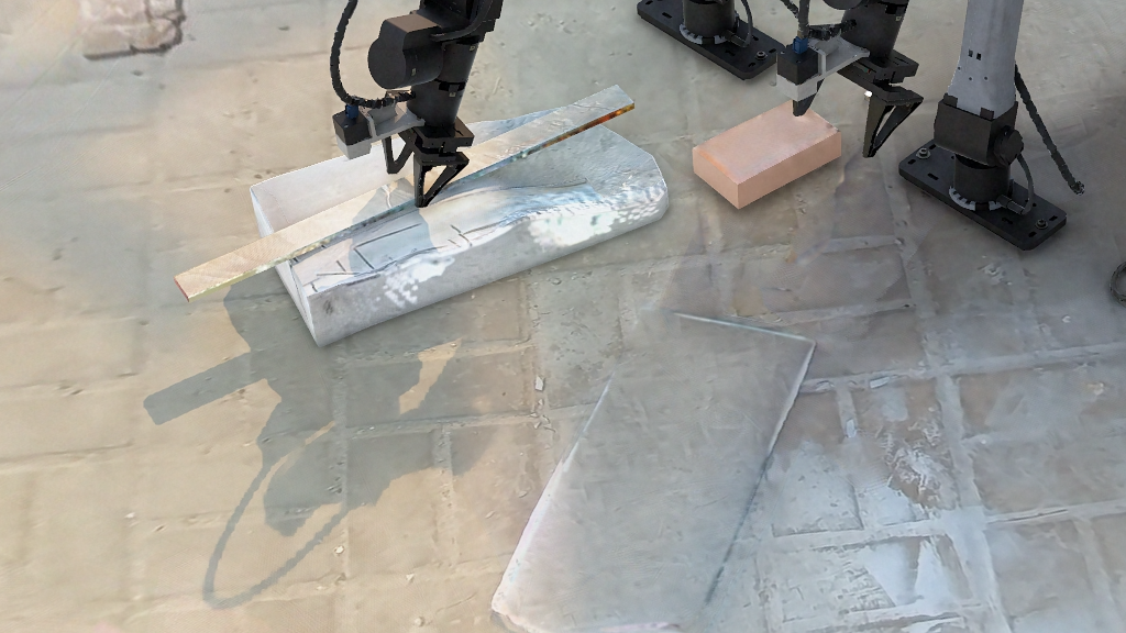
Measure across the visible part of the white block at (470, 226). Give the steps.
Real size ≈ 11.3 cm
Edges: (455, 187), (492, 281)
Apparent size = √((492 − 455)² + (281 − 187)²) = 101 px
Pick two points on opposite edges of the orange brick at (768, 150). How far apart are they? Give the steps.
Real size ≈ 15.5 cm
Edges: (707, 183), (825, 120)
Apparent size = √((825 − 707)² + (183 − 120)²) = 134 px
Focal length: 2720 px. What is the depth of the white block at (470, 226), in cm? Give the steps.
Depth = focal length × real size / apparent size = 2720 × 11.3 / 101 = 304.3 cm
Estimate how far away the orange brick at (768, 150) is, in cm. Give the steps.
Depth = focal length × real size / apparent size = 2720 × 15.5 / 134 = 314.6 cm
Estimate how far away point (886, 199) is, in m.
3.09
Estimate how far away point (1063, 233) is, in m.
3.02
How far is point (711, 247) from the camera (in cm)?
305.9
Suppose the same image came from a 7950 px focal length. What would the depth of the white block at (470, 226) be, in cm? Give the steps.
Depth = focal length × real size / apparent size = 7950 × 11.3 / 101 = 889.5 cm
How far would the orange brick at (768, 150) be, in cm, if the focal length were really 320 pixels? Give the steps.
Depth = focal length × real size / apparent size = 320 × 15.5 / 134 = 37.0 cm
